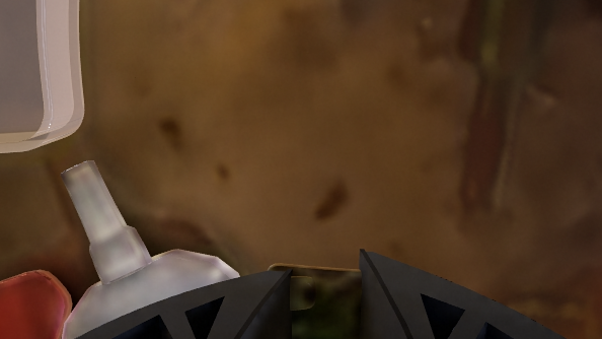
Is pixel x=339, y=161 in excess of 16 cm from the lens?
Yes
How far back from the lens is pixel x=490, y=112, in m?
I'd estimate 0.204 m.
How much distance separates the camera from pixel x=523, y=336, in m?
It's roughly 0.093 m from the lens.
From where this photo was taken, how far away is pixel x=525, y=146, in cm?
It's roughly 20.4 cm from the lens.
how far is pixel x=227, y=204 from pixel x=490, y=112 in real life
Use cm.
approx 6.6 cm
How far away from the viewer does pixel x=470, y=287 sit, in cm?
It's about 20.7 cm away.
